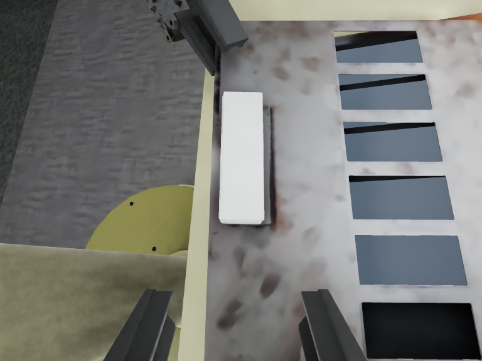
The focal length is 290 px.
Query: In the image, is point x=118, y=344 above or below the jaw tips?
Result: Below.
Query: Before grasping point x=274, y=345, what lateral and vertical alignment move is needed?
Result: Right 2.4 cm, down 6.7 cm.
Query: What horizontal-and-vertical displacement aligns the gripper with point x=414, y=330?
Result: Right 13.1 cm, down 7.7 cm.
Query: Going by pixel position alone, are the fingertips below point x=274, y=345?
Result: No.
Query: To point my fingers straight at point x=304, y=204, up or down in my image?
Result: Up.
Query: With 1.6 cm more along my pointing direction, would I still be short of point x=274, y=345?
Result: Yes.
